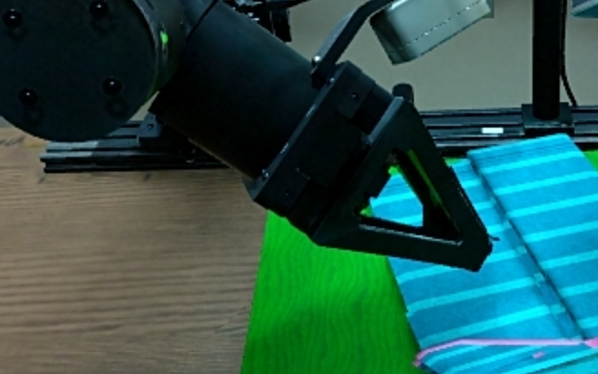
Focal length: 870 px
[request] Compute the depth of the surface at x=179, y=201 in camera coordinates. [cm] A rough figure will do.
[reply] 75
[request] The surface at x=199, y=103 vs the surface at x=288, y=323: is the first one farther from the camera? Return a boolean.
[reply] False
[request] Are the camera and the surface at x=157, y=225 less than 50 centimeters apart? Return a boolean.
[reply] False
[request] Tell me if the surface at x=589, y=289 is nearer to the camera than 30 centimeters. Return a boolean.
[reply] False
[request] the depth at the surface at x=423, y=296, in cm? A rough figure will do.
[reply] 49
